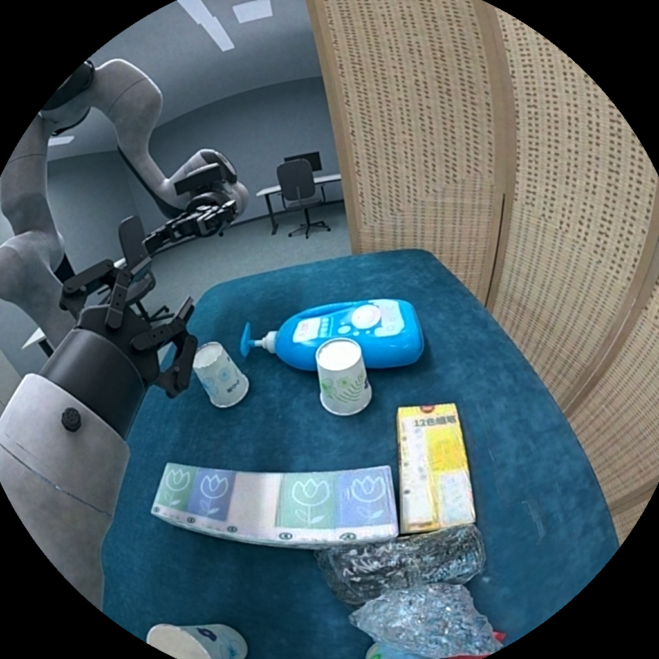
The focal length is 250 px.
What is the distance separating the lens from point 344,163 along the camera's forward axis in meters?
0.562

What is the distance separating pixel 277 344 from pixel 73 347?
0.950ft

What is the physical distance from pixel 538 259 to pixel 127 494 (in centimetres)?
108.7

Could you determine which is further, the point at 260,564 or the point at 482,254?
the point at 482,254

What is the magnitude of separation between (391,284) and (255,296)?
336 mm

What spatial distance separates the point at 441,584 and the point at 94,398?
260mm

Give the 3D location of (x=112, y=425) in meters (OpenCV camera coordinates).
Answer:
(-0.123, 0.054, 0.097)

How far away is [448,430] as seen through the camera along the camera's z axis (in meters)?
0.249

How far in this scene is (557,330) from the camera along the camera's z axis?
55.9 cm

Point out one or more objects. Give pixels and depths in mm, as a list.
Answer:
- dark plastic bag (432, 571): 120 mm
- white paper cup (213, 378): 322 mm
- yellow small box (446, 499): 189 mm
- long tissue box (359, 517): 176 mm

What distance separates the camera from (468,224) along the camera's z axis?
0.652m

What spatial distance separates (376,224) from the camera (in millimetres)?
680

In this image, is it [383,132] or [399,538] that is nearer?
[399,538]

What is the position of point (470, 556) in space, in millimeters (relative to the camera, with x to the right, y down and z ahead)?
(117, 187, 121)

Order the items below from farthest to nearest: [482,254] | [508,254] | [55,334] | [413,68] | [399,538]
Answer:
[482,254], [508,254], [413,68], [55,334], [399,538]

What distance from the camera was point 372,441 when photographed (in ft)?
0.920

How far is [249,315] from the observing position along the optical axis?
54.8cm

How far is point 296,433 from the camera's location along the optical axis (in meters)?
0.305
